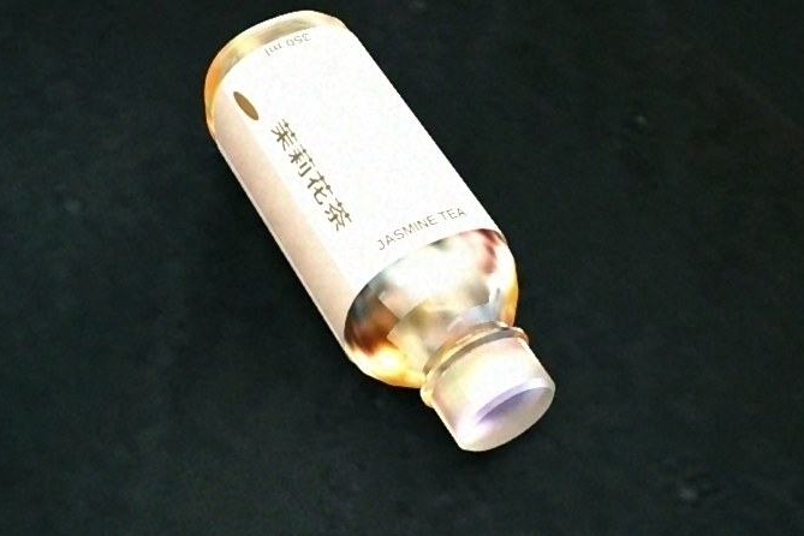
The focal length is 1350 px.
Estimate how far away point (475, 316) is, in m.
0.455
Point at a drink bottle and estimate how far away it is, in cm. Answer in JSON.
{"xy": [387, 305], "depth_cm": 45.4}
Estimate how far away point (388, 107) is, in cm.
49.1
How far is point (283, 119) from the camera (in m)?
0.488
